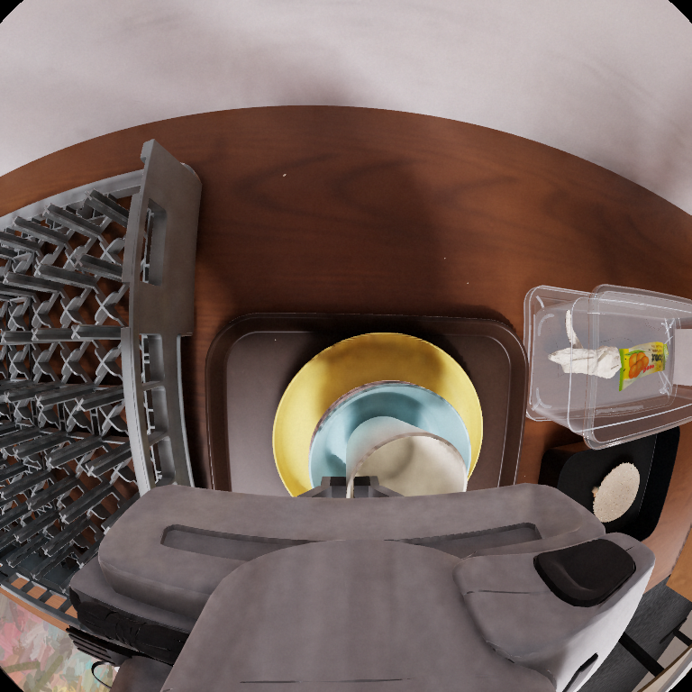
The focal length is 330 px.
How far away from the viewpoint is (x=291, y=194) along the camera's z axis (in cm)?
28.3

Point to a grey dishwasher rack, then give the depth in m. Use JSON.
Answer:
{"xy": [180, 193], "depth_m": 0.232}

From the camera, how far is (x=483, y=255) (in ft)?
0.972

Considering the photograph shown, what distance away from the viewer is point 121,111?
0.766 feet

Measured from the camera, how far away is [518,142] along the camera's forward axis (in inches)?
11.77

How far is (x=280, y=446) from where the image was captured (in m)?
0.268

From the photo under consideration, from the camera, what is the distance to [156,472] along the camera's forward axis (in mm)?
259

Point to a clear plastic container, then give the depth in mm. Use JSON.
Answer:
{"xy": [644, 387], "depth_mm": 306}

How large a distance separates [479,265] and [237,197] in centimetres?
24.5

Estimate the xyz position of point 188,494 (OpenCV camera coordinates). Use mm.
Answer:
(-73, 69, 129)

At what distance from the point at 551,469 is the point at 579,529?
24.9cm

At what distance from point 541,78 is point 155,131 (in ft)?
1.342

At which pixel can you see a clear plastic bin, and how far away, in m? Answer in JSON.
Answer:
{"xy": [569, 323], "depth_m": 0.234}

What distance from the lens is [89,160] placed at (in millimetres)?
264

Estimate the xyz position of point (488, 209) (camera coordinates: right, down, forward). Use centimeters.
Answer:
(14.8, -14.2, 29.6)

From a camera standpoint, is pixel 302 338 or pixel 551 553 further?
pixel 302 338

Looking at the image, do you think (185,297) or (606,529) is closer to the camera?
(185,297)

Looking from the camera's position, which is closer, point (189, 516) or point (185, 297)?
point (189, 516)

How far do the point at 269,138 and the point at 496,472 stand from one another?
16.35 inches

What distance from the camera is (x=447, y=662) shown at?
0.098 feet
